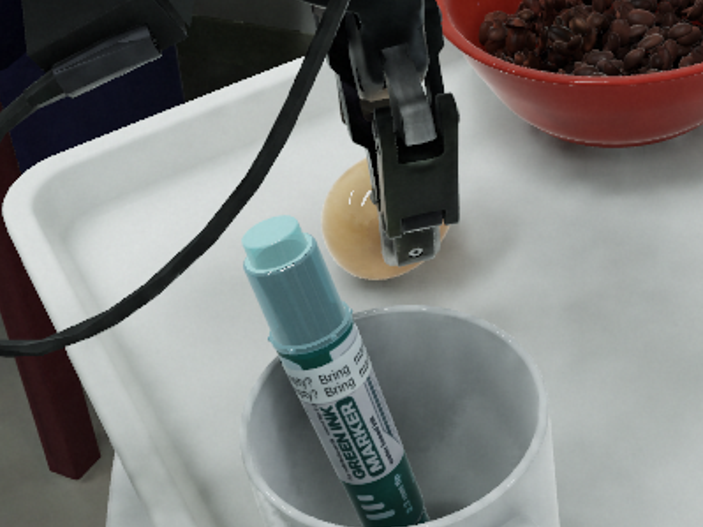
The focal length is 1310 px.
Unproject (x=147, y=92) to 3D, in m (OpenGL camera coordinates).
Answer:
(-0.257, 0.215, -1.653)

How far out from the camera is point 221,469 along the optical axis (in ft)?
1.526

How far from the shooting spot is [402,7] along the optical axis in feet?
1.301

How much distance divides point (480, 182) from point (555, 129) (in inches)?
1.55

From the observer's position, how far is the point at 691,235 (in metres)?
0.518

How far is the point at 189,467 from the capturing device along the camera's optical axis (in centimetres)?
46.6

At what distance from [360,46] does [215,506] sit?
0.165 m

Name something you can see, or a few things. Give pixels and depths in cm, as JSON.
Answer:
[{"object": "green marker", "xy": [370, 480], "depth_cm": 36.7}]

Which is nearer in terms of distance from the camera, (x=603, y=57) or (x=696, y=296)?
(x=696, y=296)

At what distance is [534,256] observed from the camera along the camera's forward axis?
0.524 metres

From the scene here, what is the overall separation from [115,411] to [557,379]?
158 millimetres

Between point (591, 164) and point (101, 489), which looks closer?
point (591, 164)

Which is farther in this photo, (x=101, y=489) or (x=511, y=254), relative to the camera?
(x=101, y=489)

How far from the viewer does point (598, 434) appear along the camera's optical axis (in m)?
0.450

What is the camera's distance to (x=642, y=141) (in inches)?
22.16

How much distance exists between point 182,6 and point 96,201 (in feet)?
0.869

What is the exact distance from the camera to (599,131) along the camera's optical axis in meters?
0.547

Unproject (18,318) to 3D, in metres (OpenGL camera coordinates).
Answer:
(-0.341, -0.056, -1.344)
